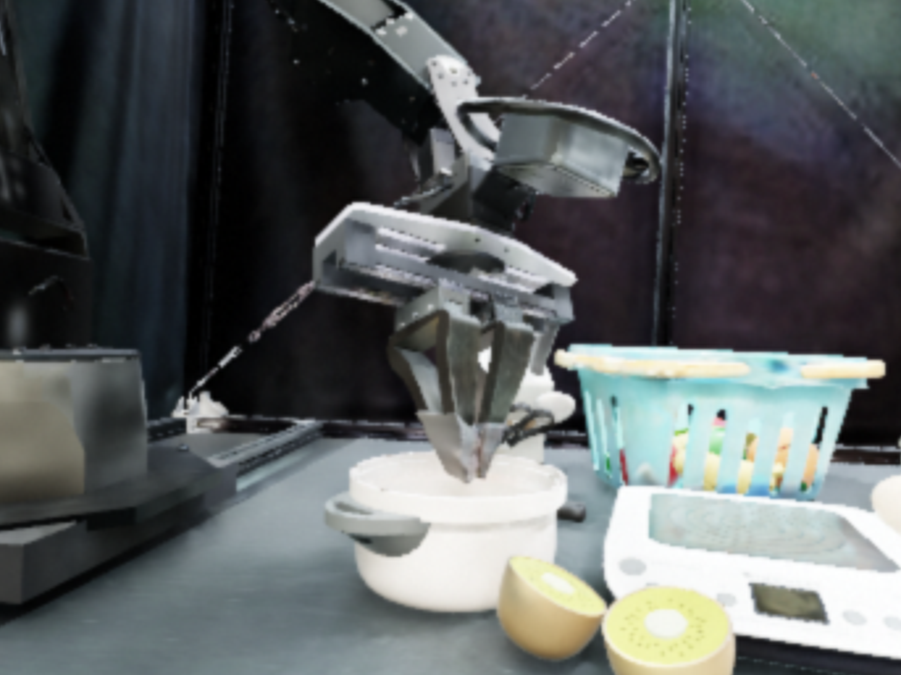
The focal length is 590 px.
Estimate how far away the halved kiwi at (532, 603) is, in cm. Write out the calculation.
True span: about 4.1 cm
Edges: (499, 587), (593, 634)
Span in the image = sqrt((593 - 499)^2 + (634 - 587)^2) = 105 px
Distance from the camera = focal length * true span / span in the image = 590 * 4.1 / 105 = 23.0 cm
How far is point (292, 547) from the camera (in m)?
0.358
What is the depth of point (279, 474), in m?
0.551
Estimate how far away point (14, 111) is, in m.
0.342
